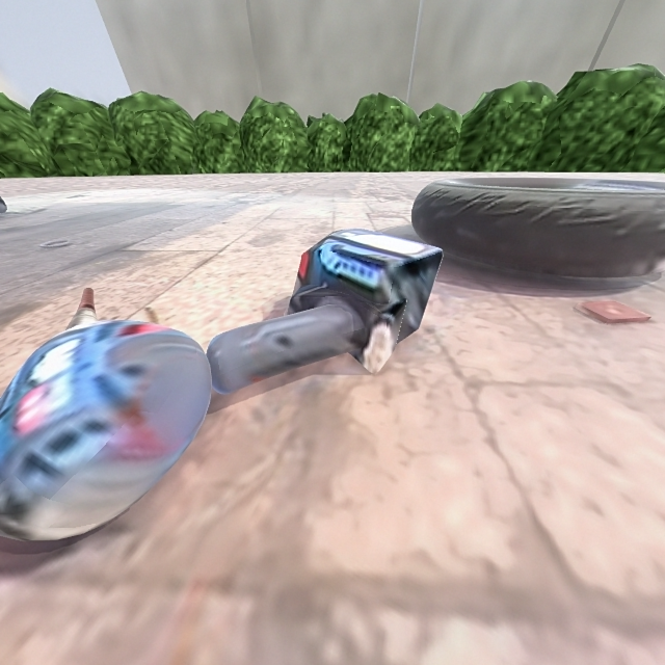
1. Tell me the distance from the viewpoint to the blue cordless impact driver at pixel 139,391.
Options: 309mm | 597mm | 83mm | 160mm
83mm
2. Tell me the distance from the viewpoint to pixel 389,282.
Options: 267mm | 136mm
136mm
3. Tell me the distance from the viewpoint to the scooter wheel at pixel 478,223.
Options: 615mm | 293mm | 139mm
293mm
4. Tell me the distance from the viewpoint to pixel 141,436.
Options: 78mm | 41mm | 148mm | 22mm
78mm
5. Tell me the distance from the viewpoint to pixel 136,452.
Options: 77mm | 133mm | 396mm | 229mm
77mm
